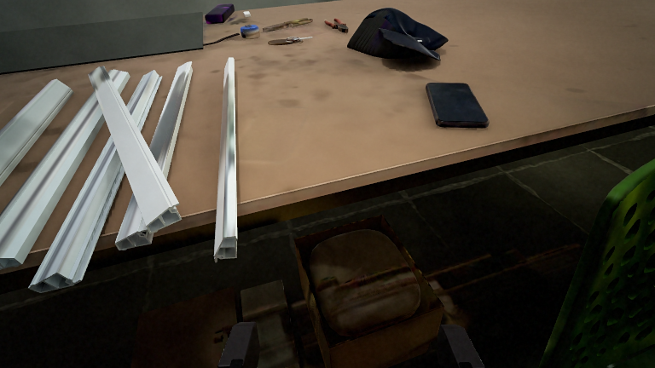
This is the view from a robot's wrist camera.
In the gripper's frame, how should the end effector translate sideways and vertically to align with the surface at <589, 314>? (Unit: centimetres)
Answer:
To line the gripper up with the surface at <589, 314> in its own frame, it should move 31.5 cm right and 19.3 cm down.
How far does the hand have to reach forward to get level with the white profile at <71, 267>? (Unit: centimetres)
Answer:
That'd be 11.9 cm.
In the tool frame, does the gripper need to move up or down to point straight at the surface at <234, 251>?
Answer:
To aim directly at the surface at <234, 251>, the end effector must shift, in its own frame, down.
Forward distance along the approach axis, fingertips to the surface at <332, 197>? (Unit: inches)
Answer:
The surface at <332, 197>: 10.3 in.
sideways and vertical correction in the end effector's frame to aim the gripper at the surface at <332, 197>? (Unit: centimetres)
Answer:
It's 0.2 cm left and 6.3 cm down in the gripper's frame.
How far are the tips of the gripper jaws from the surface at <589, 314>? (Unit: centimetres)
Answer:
The gap is 41.8 cm.
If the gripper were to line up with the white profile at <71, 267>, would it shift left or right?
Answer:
It's left for the white profile at <71, 267>.
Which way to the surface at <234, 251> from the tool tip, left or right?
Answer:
Left, judging by the image.
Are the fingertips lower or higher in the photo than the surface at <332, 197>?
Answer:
The fingertips are lower in the photo.
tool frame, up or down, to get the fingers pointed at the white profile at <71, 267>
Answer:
The gripper should go down.
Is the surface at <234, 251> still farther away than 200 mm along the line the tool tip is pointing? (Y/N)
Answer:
N.
